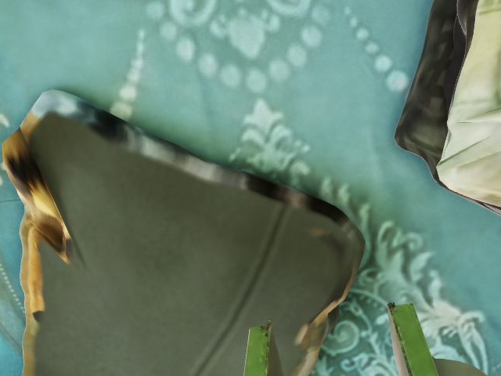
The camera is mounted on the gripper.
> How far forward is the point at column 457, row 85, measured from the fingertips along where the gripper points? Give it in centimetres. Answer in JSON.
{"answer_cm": 14.4}
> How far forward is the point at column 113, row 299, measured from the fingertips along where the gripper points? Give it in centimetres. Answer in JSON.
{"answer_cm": 19.3}
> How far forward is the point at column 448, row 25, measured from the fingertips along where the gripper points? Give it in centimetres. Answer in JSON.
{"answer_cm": 22.0}
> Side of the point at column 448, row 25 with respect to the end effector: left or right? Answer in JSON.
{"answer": "right"}
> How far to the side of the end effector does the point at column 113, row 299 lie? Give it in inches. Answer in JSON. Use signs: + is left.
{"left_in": 5.9}
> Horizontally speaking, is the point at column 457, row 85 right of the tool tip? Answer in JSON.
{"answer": true}
